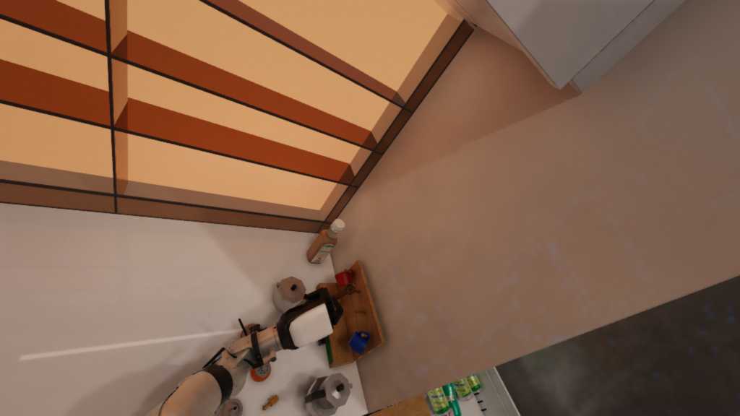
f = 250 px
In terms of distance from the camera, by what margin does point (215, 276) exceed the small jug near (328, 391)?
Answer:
around 5.7 inches
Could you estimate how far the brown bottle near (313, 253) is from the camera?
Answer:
around 33.2 inches
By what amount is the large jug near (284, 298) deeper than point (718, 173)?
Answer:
around 15.5 inches
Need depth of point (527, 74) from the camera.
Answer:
around 18.1 inches
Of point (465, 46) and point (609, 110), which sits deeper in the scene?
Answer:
point (465, 46)
